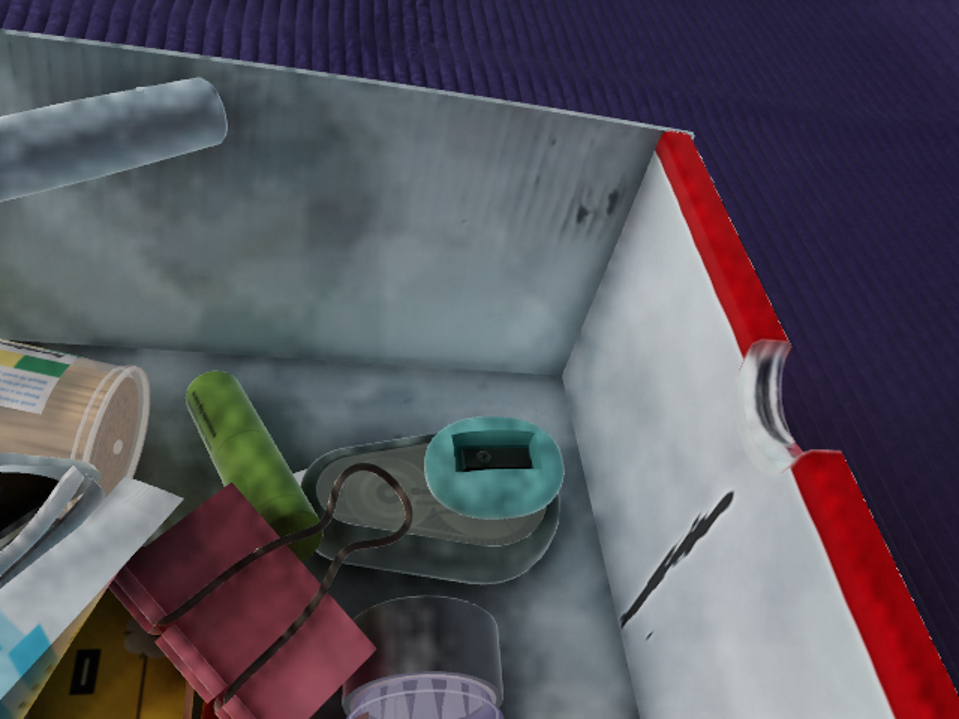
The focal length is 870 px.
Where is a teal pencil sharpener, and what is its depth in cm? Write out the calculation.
Location: (525, 459)
Endpoints: (424, 468), (563, 468)
Size in the image = 563 - 424 = 139 px
Physical size: about 3.9 cm
Distance from the camera = focal length * physical size / size in the image = 870 * 3.9 / 139 = 24.4 cm
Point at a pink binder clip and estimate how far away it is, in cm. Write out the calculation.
Location: (243, 623)
Endpoints: (217, 492), (362, 663)
Size in the image = sqrt((362 - 217)^2 + (663 - 492)^2) = 224 px
Physical size: about 5.0 cm
Distance from the camera = focal length * physical size / size in the image = 870 * 5.0 / 224 = 19.4 cm
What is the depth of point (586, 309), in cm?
29.4
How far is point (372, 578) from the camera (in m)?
0.25
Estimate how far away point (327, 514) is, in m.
0.20
